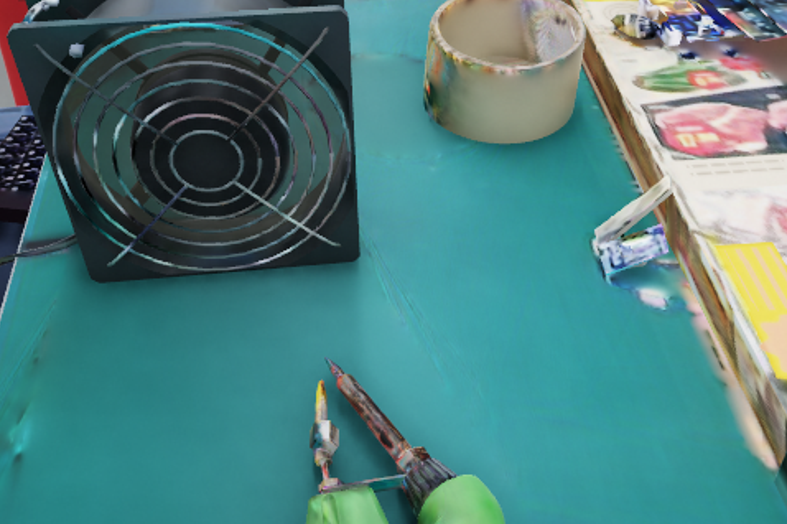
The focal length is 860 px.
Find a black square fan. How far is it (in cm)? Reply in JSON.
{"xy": [142, 124], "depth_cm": 32.4}
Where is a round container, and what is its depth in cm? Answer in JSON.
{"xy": [491, 37], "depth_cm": 49.8}
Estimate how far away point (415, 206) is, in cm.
42.3
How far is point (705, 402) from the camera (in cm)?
34.3
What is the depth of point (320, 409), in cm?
31.8
